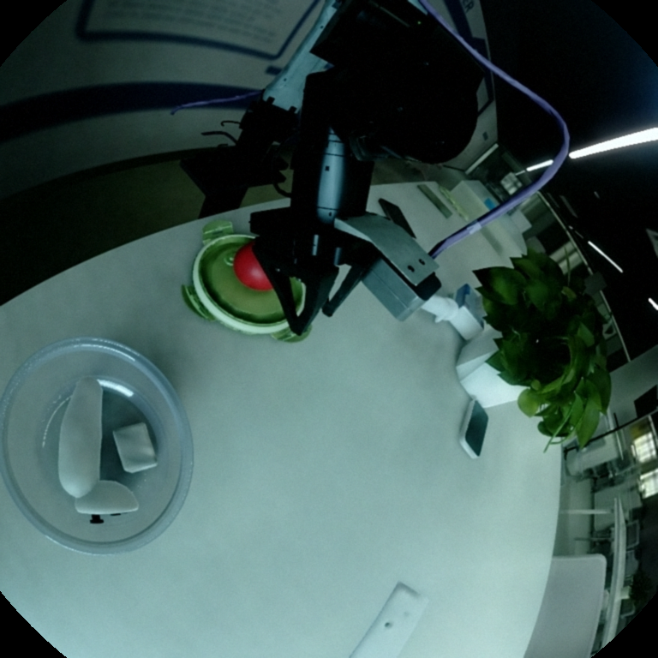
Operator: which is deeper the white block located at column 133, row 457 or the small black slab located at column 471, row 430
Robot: the small black slab
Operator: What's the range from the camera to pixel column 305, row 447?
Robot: 31.1 cm
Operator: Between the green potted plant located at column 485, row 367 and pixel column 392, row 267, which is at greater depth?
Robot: the green potted plant located at column 485, row 367
